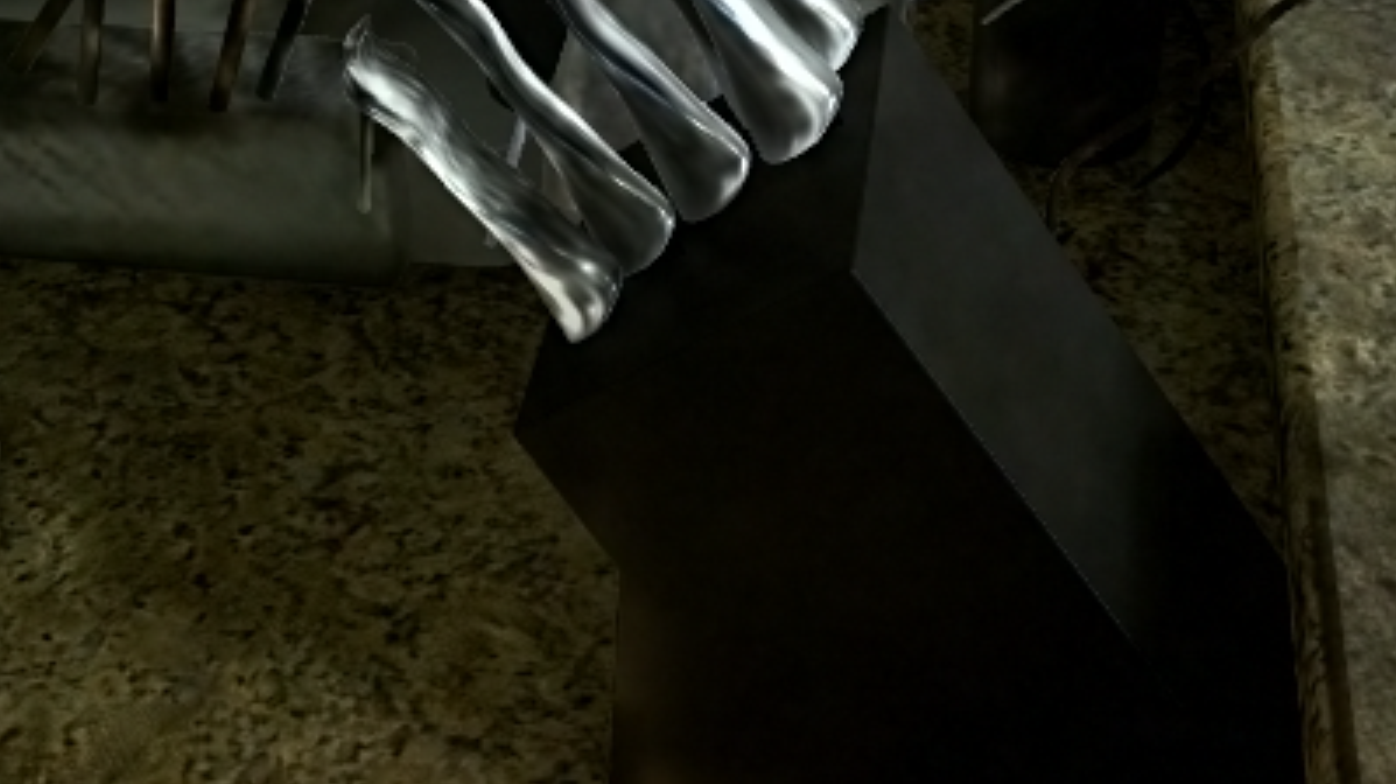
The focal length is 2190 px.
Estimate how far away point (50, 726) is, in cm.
70.2
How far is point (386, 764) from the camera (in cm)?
68.2
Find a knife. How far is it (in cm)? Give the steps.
Location: (582, 295)
Opposite edges: (350, 33), (608, 316)
Size in pixels = sqrt((608 - 350)^2 + (316 - 33)^2) = 383 px
Physical size: about 10.5 cm
Depth = focal length * physical size / size in pixels = 2190 * 10.5 / 383 = 60.0 cm
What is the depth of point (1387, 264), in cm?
69.1
